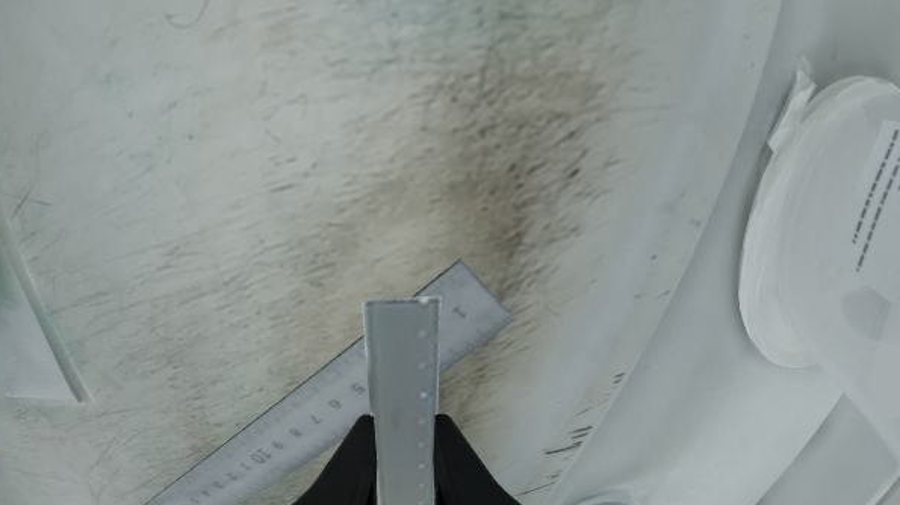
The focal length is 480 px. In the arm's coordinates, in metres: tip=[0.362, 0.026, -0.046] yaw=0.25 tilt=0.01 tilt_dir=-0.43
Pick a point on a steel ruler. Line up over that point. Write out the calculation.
Steel ruler: at (289, 443)
Going straight down, the gripper lands at: (403, 351)
Error right in the image ≈ -0.040 m
Error up in the image ≈ -0.039 m
Image right, in the arm's axes = (cos(yaw), sin(yaw)) = (cos(0.25), sin(0.25)) = (0.969, 0.247)
Image up, in the arm's axes = (-sin(yaw), cos(yaw)) = (-0.247, 0.969)
Move = error right * image right + error up * image up = -0.040 * (0.969, 0.247) + (-0.039) * (-0.247, 0.969) = (-0.029, -0.048) m
Target = tip + move = (0.362, 0.026) + (-0.029, -0.048) = (0.333, -0.022) m
Length of the move = sqrt((-0.029)^2 + (-0.048)^2) = 0.056 m
Already lined up (within 0.02 m)? 0.056 >= 0.02, so no
